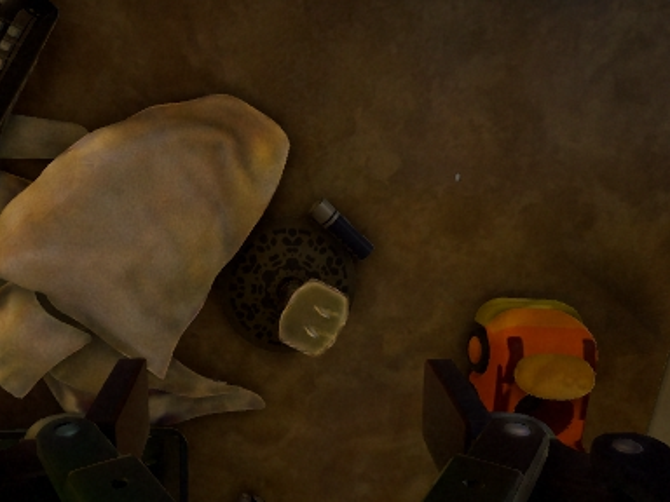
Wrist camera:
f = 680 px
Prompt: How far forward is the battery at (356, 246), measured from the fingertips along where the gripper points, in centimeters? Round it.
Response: 28 cm

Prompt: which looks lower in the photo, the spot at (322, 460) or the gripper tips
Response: The spot at (322, 460)

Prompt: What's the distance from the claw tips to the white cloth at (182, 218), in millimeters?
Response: 244 mm

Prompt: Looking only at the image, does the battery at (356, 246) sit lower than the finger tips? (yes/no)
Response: No

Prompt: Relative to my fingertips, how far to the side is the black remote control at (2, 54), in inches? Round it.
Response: Left by 6 in

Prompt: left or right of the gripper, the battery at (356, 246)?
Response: Right

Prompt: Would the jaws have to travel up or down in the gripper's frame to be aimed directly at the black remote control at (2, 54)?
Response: Up

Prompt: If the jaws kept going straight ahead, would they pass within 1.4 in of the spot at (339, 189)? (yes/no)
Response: No

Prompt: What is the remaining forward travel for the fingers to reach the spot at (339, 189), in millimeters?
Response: 291 mm

